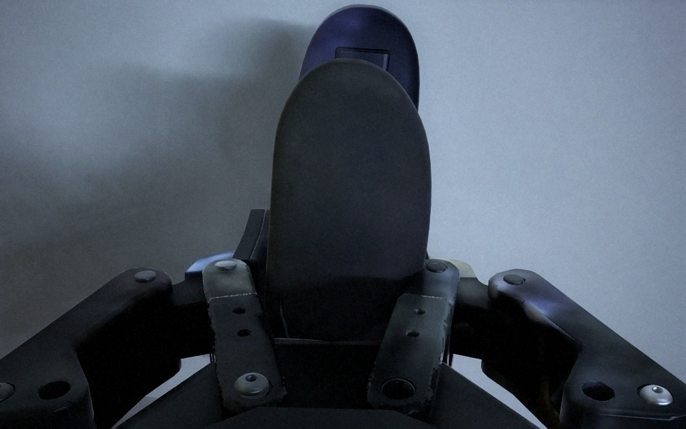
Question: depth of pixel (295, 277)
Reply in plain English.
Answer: Pixel (295, 277) is at a depth of 16.5 cm.

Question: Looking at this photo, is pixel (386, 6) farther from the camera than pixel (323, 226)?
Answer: Yes.

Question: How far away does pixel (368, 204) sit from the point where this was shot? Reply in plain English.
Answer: From the viewpoint of this photo, pixel (368, 204) is 15.9 cm away.

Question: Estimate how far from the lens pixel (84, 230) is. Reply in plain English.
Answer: In camera coordinates, pixel (84, 230) has a depth of 27.3 cm.

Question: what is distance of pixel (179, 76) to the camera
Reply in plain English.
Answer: Looking through the camera, pixel (179, 76) is about 24.8 cm away.

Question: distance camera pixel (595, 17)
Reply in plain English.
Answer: Pixel (595, 17) lies at roughly 24.0 cm from the camera.

